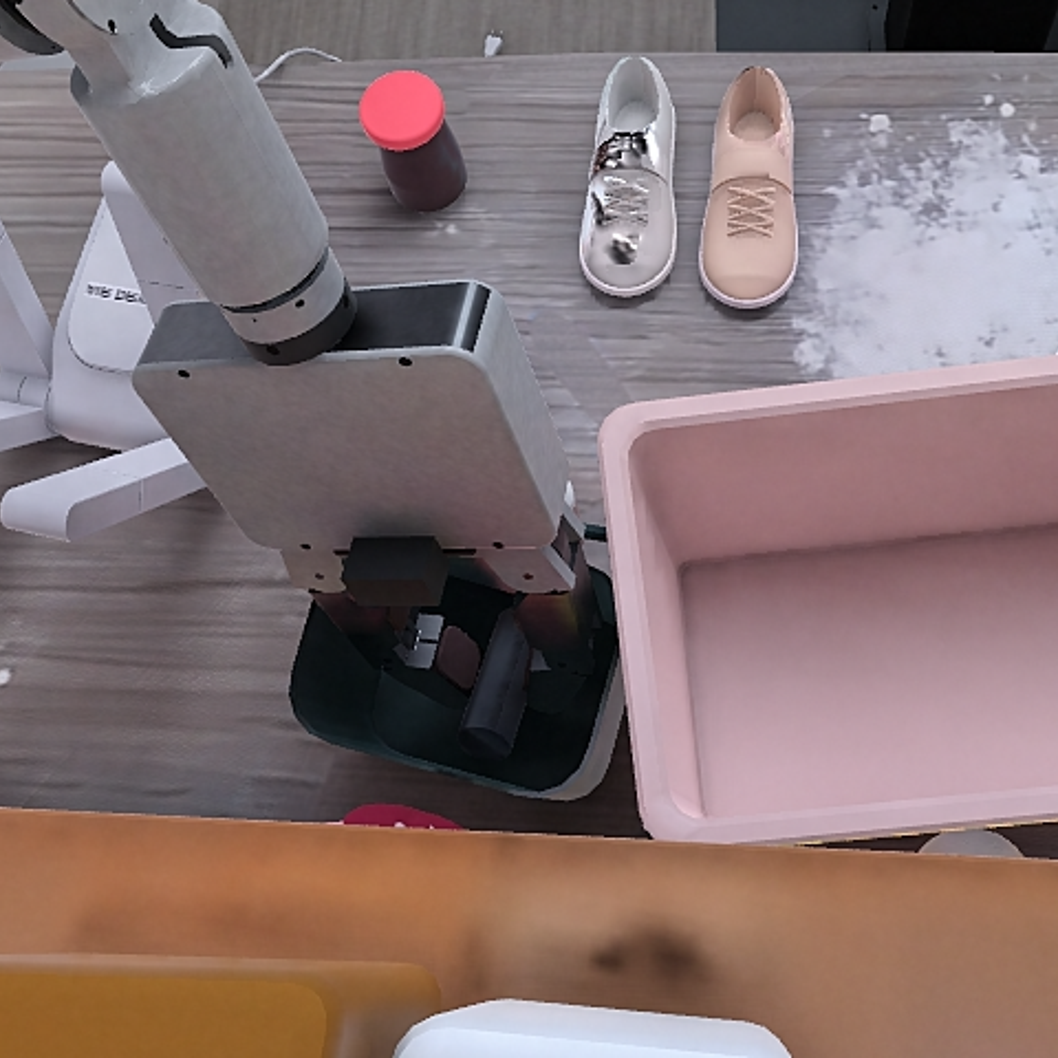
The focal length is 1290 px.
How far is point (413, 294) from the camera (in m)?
0.495
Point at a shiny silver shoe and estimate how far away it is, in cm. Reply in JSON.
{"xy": [633, 239], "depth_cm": 83.4}
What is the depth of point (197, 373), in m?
0.508
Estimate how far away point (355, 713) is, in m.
0.750
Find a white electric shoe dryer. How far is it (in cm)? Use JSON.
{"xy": [117, 272], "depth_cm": 82.2}
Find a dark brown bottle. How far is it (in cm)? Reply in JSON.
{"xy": [439, 184], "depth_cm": 86.3}
